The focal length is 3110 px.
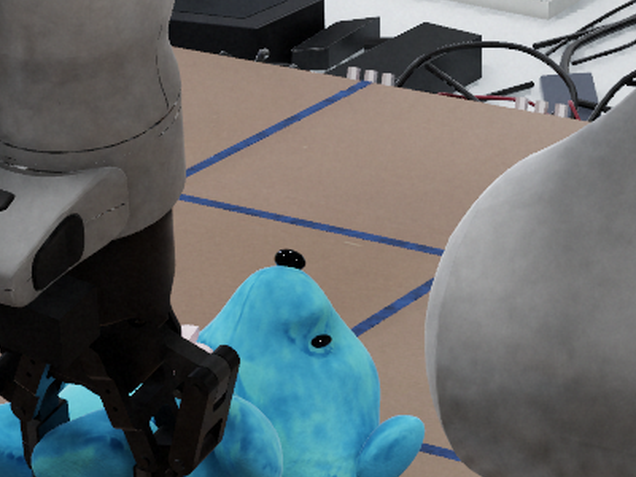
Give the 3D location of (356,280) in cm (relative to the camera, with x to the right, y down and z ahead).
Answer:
(2.3, 2.5, 184.5)

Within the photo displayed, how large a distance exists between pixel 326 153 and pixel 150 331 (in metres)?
0.783

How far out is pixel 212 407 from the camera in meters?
1.290

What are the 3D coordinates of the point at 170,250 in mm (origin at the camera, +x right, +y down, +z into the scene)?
(-61, 5, 1278)

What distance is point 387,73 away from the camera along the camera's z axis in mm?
2250

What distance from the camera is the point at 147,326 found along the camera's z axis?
1.279 metres

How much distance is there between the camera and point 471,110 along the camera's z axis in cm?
212.5

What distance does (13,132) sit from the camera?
120.5 centimetres

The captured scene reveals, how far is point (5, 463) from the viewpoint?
141.1cm

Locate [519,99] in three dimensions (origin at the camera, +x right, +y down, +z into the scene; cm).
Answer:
(14.2, -9.8, 219.2)

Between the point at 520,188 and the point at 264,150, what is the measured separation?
4.063ft

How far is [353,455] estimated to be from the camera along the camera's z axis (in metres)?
1.435

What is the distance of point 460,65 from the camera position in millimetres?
2413

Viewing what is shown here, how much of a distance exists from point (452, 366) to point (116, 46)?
38.8cm

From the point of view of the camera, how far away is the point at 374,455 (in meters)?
1.430
